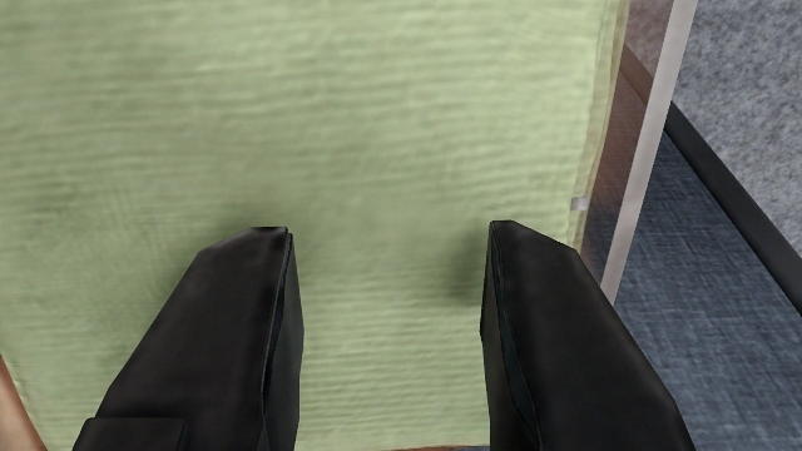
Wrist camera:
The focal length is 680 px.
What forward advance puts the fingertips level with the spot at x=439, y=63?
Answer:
0.6 cm.
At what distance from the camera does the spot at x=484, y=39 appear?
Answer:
8.8 cm.
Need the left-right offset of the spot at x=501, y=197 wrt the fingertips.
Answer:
Right by 1.6 cm.
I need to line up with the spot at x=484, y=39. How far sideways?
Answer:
Right by 1.2 cm.
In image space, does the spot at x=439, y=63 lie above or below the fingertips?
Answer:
Above.
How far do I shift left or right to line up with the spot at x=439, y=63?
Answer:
Right by 0.6 cm.
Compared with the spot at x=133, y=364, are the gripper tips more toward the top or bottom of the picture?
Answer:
Top.
